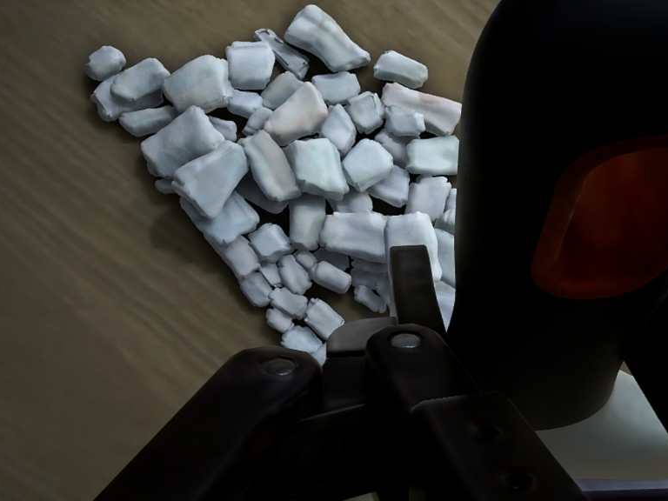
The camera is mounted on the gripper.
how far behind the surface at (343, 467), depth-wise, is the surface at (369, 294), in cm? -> Roughly 23.5 cm.
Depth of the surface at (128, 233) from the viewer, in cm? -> Roughly 36.4 cm.
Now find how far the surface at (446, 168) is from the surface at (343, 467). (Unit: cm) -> Roughly 24.4 cm.
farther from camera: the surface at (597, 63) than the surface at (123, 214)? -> No.
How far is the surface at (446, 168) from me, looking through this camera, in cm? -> Roughly 35.3 cm.
